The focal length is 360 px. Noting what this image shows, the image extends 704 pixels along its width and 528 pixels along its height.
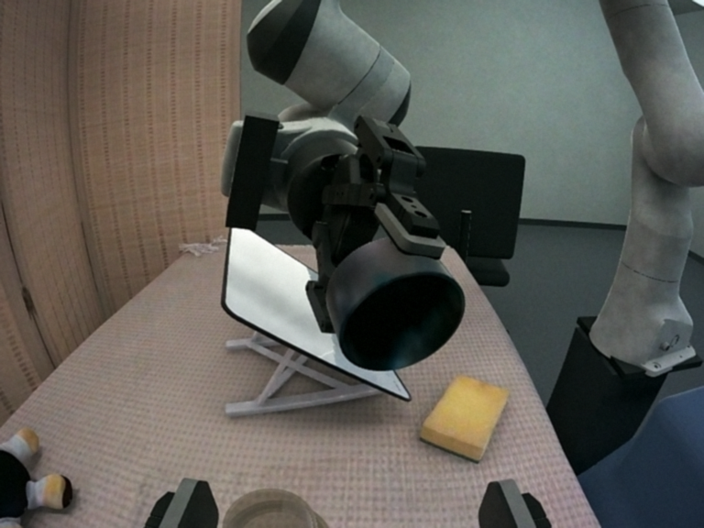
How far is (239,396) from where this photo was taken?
1.366ft

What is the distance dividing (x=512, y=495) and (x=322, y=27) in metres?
0.34

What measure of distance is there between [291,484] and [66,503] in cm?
23.1

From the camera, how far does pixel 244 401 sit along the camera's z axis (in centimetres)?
39.5

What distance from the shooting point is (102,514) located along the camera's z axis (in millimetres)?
230

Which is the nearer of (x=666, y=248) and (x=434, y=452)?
(x=434, y=452)

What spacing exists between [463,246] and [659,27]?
3.539 ft

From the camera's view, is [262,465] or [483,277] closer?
[262,465]

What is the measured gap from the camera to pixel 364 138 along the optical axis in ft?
0.64

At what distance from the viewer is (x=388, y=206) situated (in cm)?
17.2

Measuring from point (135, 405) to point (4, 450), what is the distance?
0.19m

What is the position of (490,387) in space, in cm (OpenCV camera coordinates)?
(16.4, 14.5, 38.9)

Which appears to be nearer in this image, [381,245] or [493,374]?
[381,245]

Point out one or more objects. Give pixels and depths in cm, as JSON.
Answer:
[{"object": "yellow sponge", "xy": [467, 428], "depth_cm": 33.3}, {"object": "folding stand", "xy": [345, 393], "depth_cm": 41.4}]

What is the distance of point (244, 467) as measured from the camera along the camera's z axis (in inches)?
12.43

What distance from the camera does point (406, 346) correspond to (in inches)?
7.14

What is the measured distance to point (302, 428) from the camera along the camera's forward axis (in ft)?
1.22

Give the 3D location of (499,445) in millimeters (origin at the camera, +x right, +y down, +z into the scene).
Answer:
(161, 198, 339)
